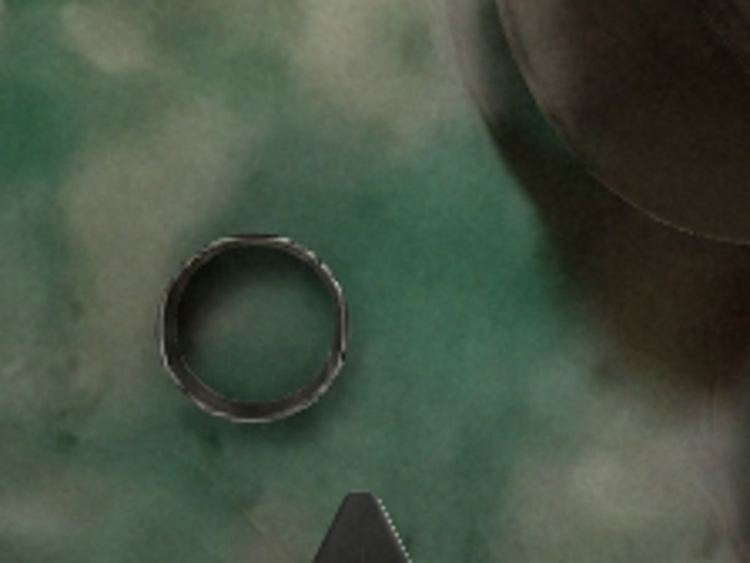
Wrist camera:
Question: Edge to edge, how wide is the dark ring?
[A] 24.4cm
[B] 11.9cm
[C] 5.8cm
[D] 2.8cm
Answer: C

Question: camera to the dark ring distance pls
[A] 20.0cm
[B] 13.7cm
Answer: A

